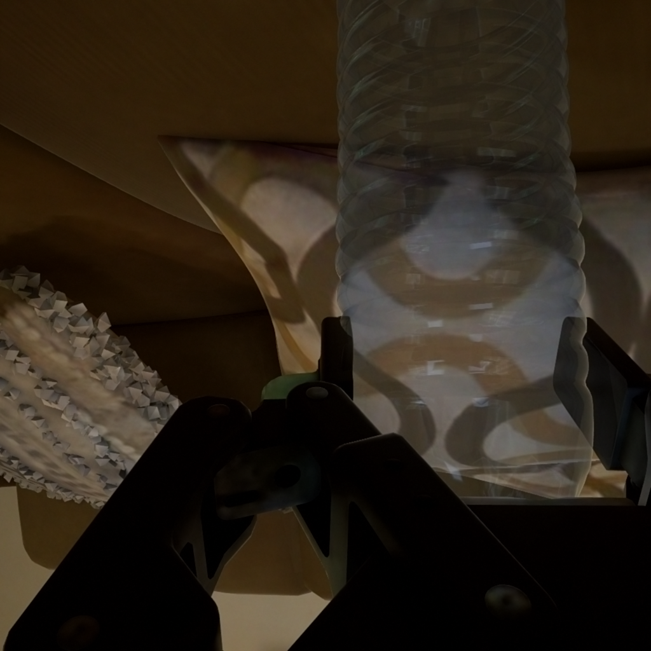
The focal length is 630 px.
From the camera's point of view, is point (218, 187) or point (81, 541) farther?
point (218, 187)

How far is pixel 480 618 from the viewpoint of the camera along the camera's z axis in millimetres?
68

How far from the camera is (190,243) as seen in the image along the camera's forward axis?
602 millimetres

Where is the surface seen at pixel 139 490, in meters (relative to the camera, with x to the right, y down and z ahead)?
(-0.028, 0.025, 0.094)

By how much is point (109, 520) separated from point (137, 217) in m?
0.474

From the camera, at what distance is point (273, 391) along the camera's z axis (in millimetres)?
131

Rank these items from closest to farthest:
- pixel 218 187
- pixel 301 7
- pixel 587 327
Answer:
pixel 587 327
pixel 301 7
pixel 218 187

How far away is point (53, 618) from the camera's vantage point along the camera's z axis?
73 millimetres

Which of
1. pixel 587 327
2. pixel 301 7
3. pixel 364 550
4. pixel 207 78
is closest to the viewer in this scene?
pixel 364 550

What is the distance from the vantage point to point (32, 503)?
1.099 m

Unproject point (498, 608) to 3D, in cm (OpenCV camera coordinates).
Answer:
(1.9, 3.1, 6.9)

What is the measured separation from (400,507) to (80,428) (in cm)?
60.6

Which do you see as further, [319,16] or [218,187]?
[218,187]

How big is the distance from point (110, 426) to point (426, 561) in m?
0.596

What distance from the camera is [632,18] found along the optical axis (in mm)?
217

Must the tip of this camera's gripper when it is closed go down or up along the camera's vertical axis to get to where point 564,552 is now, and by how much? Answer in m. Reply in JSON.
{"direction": "down", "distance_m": 0.026}

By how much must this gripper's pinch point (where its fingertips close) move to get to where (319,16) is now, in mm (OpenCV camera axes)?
(-36, -112, 49)

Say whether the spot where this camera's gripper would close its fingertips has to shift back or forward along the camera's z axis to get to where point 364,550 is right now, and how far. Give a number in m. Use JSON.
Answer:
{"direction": "back", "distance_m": 0.067}

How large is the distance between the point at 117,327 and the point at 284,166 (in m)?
0.815

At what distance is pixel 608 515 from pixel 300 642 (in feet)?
0.163

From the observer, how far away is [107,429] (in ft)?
2.060

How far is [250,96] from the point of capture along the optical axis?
0.877 feet

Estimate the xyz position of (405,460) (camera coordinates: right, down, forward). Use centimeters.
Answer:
(1.2, 2.0, 9.4)

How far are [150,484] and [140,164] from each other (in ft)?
0.997

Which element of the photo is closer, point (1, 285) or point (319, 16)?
point (319, 16)

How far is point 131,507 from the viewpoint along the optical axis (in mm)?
91

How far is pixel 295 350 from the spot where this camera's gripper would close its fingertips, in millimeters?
241
